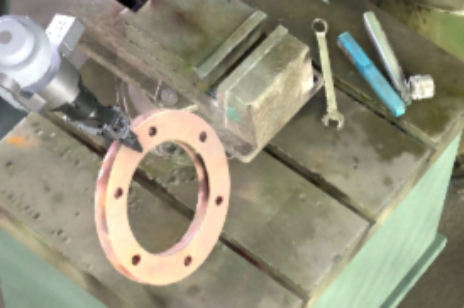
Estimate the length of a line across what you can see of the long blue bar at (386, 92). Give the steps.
True span ≈ 10.6 cm
Opposite edges: (365, 66), (402, 113)
Apparent span = √((402 - 365)² + (113 - 66)²) = 60 px
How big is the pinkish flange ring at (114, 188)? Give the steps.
True span ≈ 26.2 cm
Opposite edges: (147, 283), (176, 110)
Apparent span = √((176 - 147)² + (283 - 110)²) = 175 px
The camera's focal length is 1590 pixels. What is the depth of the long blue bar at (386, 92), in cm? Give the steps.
Distance = focal length · true span / apparent span = 1590 · 10.6 / 60 = 280.9 cm
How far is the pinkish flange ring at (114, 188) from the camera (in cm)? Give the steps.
Distance = focal length · true span / apparent span = 1590 · 26.2 / 175 = 238.0 cm
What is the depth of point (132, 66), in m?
2.615
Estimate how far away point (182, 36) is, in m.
2.533
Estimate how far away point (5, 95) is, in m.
2.097
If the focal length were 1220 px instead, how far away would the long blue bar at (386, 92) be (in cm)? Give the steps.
Distance = focal length · true span / apparent span = 1220 · 10.6 / 60 = 215.5 cm
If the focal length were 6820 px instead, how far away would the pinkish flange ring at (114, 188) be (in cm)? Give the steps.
Distance = focal length · true span / apparent span = 6820 · 26.2 / 175 = 1021.1 cm
